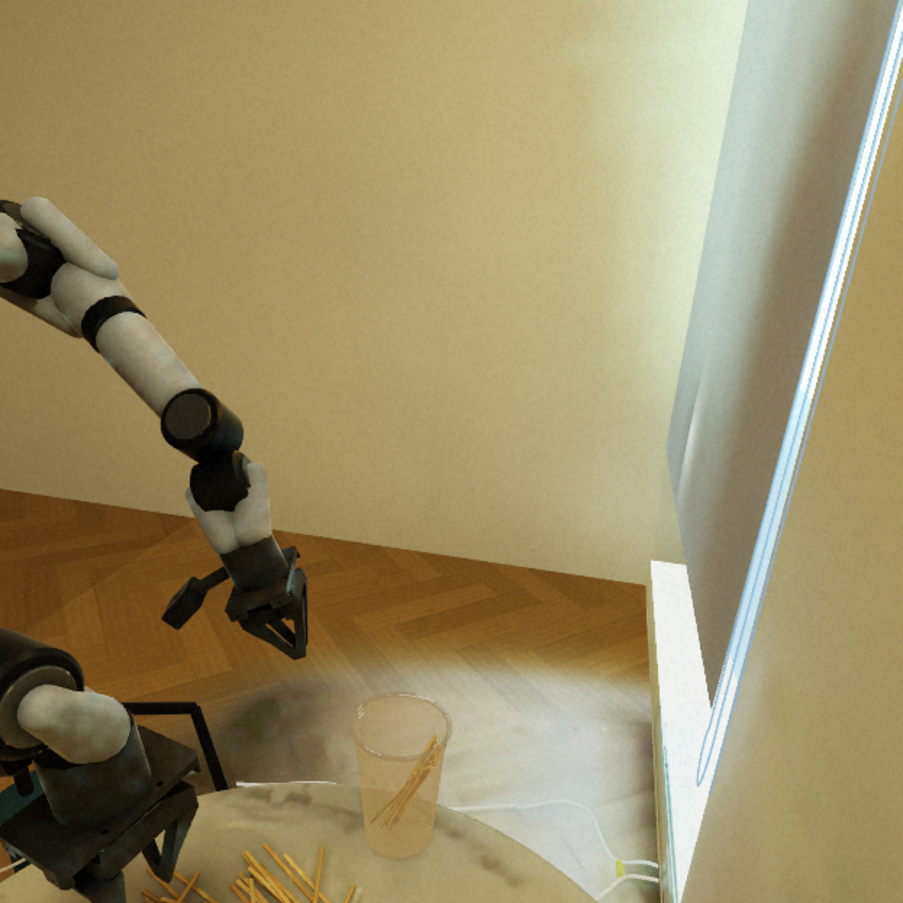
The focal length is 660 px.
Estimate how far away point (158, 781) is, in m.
0.41
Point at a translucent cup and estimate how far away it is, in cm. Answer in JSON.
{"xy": [408, 802], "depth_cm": 68.7}
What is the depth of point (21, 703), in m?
0.32
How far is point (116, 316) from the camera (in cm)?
67.6
